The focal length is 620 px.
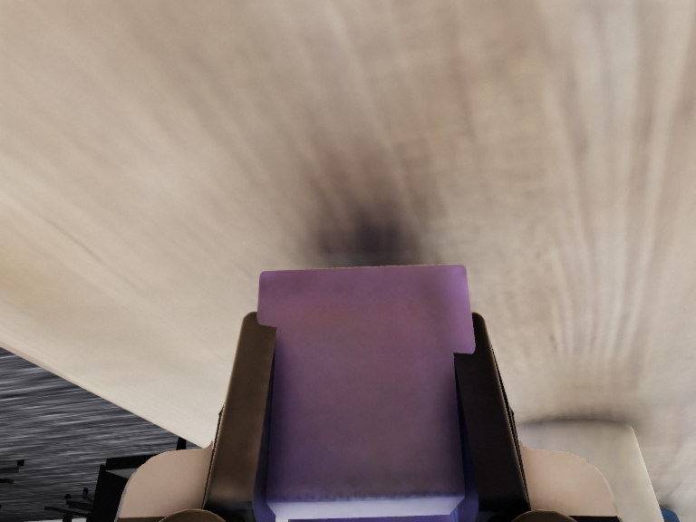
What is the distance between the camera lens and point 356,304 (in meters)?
0.106

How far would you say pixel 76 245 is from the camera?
0.135 metres

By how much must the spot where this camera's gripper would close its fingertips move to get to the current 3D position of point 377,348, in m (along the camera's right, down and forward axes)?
(0.002, -0.002, -0.015)

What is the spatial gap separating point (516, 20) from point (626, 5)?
1.4cm

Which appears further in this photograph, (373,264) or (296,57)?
(373,264)

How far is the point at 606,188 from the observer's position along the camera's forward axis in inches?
4.63

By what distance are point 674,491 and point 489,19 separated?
1.235ft

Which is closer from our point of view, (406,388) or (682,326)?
(406,388)

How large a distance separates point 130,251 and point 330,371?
0.201ft

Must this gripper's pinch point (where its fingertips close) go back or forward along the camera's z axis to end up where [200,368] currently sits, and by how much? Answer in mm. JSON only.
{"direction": "forward", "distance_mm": 81}

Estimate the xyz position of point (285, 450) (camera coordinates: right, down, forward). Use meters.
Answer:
(-0.010, 0.029, 0.095)

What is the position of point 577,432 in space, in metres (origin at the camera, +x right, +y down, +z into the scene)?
(0.088, 0.066, 0.238)

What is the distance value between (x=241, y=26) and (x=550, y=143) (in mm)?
55

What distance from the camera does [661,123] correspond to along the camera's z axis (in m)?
0.102

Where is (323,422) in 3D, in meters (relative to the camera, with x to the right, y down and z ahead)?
(-0.004, 0.025, 0.097)

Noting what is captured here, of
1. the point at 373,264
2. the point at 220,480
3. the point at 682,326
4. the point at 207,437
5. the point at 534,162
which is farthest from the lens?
the point at 207,437

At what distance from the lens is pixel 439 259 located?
0.140m

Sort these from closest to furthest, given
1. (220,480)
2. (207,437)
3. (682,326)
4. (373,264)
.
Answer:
(220,480), (373,264), (682,326), (207,437)

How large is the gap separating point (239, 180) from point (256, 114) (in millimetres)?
18

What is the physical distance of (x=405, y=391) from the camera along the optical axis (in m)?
0.098

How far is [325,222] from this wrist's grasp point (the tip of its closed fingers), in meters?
0.027

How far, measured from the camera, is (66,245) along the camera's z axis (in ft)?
0.443

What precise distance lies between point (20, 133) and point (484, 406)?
0.287 feet

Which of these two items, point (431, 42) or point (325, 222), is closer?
point (431, 42)

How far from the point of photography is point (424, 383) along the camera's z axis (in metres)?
0.099

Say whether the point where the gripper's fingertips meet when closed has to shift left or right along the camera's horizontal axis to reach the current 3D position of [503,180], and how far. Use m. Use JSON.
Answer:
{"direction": "right", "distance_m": 0.026}

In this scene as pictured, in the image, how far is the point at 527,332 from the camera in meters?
0.174
